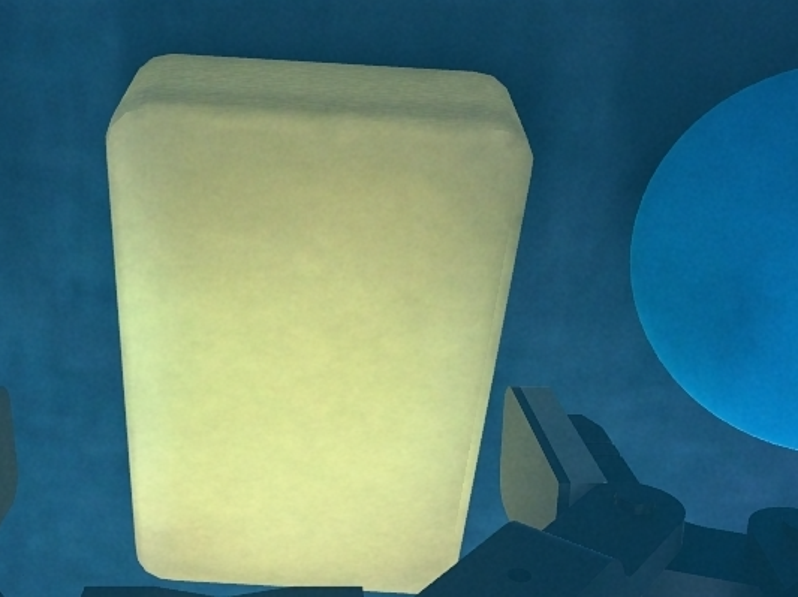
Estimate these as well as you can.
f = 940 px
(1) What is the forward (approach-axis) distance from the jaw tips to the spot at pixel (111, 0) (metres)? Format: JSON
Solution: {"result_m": 0.020}
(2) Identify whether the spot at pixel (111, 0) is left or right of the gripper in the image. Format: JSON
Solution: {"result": "left"}
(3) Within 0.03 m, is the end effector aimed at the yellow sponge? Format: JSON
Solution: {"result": true}
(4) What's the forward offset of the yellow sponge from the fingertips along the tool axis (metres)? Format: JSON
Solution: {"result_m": 0.006}
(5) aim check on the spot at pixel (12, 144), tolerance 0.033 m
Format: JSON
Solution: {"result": false}
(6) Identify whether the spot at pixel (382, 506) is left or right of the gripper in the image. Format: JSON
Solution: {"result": "right"}
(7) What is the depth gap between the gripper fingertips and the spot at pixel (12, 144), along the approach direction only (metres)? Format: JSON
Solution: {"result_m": 0.028}
